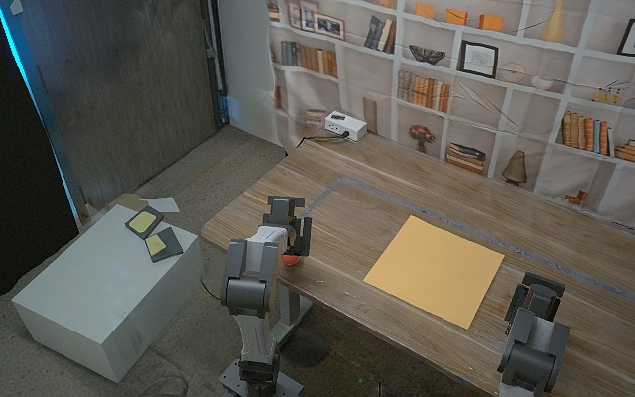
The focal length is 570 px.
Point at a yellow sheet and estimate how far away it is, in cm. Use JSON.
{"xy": [432, 279], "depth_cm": 156.6}
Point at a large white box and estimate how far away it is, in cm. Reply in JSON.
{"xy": [131, 292], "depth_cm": 226.5}
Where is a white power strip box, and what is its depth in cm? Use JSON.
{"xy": [334, 119], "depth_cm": 205.7}
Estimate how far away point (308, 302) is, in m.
2.544
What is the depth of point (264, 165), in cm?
331.4
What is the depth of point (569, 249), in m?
1.657
